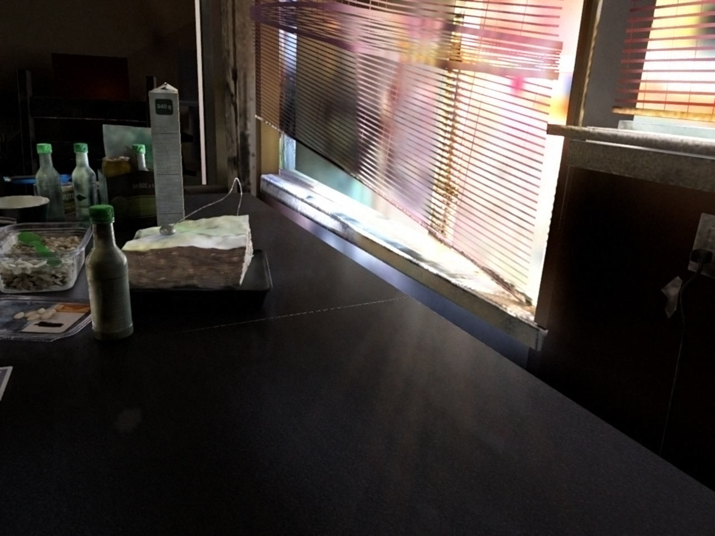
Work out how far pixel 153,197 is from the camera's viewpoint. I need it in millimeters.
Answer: roughly 1172 mm
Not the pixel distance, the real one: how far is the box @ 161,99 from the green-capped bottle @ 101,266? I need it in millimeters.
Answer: roughly 391 mm
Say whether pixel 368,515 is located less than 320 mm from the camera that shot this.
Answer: no
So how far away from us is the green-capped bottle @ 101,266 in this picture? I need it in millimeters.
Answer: roughly 651 mm
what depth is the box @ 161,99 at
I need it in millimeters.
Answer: roughly 921 mm
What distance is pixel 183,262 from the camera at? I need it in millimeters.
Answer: roughly 775 mm
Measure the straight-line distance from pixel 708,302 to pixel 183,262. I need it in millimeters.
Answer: roughly 902 mm
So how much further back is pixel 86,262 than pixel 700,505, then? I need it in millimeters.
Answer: roughly 198 mm
